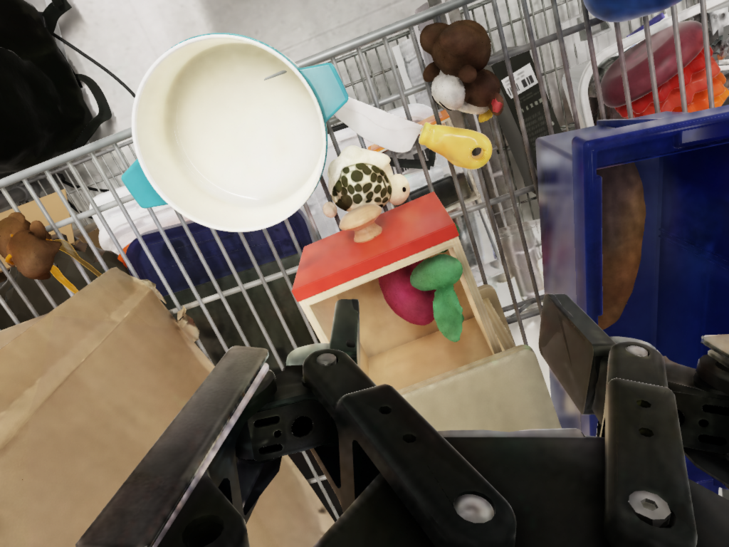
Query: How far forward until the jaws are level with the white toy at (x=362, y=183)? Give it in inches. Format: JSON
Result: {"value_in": 8.3}
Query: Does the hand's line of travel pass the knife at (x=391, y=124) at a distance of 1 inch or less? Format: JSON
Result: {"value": false}
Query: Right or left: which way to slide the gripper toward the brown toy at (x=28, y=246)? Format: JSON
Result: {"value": "left"}
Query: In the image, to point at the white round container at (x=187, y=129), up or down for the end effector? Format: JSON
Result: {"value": "up"}
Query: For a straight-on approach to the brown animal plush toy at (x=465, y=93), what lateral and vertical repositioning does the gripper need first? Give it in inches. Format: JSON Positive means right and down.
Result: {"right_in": 1.7, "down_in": -2.8}
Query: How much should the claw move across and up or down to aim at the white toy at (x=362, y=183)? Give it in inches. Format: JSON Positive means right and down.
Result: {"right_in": -1.1, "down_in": -0.4}
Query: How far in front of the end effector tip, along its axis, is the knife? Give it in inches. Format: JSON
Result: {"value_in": 9.1}
